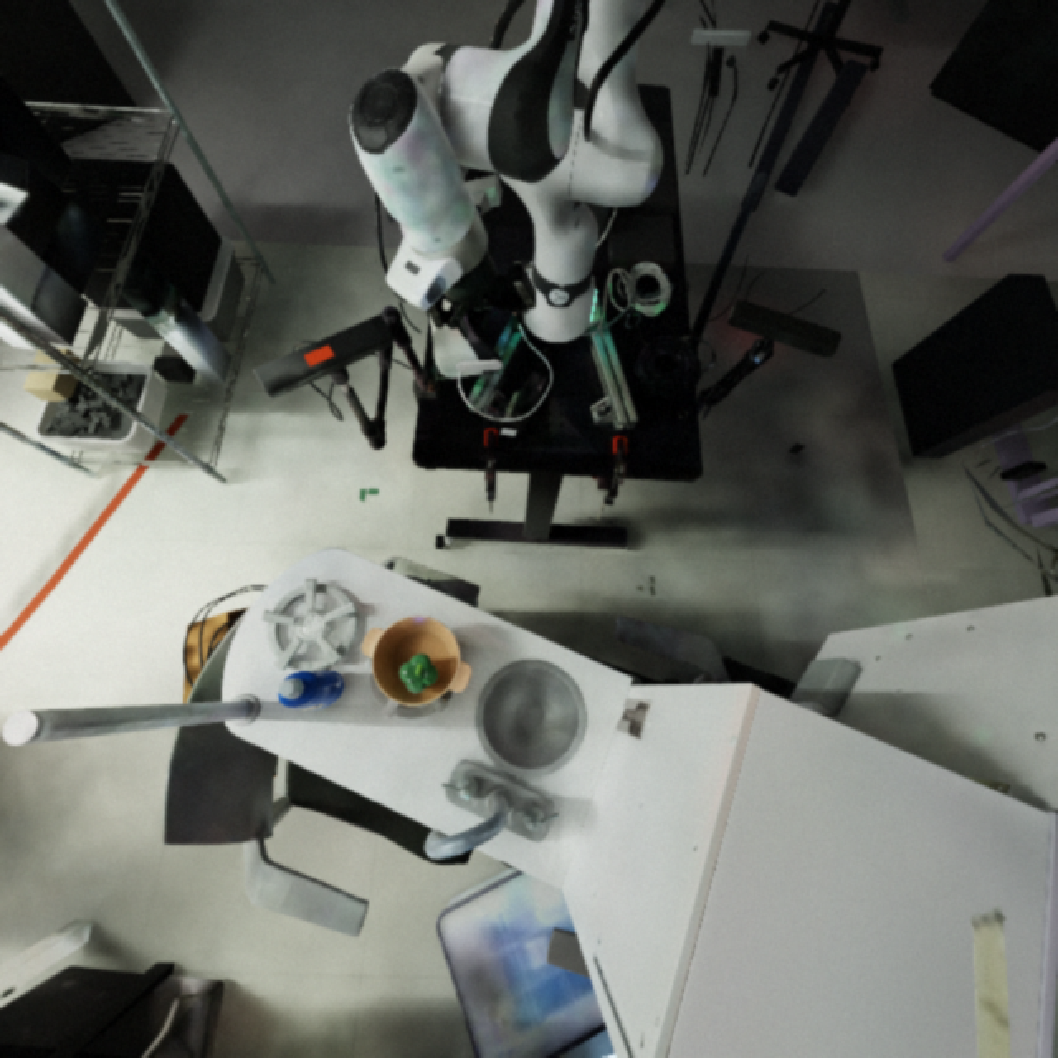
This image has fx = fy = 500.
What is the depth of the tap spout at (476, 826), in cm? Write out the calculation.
True span ≈ 10.1 cm
Opposite edges: (426, 854), (507, 810)
Span in pixels = √((507 − 426)² + (854 − 810)²) = 92 px
Distance = focal length × true span / span in pixels = 500 × 10.1 / 92 = 54.9 cm
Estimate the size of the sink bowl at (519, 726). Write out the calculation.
True span ≈ 16.3 cm
Opposite edges: (531, 660), (531, 776)
Span in pixels = 776 − 660 = 116 px
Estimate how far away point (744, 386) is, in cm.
198.1
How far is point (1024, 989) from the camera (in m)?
0.351
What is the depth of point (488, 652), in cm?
76.7
